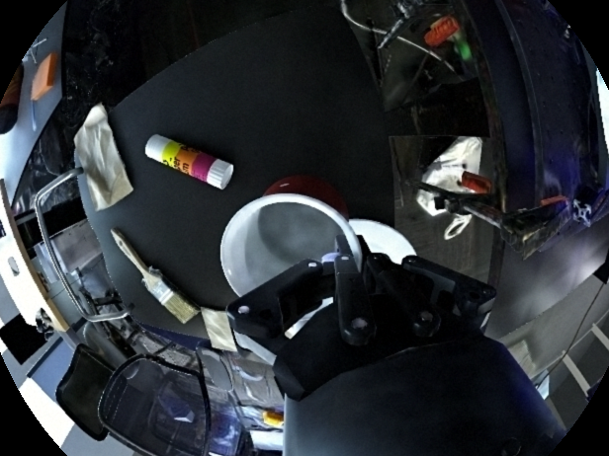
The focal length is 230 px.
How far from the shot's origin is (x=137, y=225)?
0.295 meters

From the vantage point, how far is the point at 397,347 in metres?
0.066

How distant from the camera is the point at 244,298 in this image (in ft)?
0.303

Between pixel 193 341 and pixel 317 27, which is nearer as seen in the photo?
pixel 317 27

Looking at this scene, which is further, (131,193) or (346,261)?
(131,193)

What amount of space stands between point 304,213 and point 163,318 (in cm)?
36.8

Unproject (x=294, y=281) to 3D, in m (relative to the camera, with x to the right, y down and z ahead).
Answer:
(-0.005, 0.025, 0.106)

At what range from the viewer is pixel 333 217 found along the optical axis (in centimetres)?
13.3

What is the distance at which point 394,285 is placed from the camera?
91 millimetres

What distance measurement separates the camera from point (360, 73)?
206 millimetres

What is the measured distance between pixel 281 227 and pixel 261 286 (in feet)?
0.421

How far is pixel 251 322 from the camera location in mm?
80

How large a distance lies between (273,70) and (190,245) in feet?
0.832

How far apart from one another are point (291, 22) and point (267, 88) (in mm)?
91

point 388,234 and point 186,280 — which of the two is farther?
point 186,280

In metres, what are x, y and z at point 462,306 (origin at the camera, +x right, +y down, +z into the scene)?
(0.073, 0.037, 0.084)

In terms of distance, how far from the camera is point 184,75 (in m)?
0.214
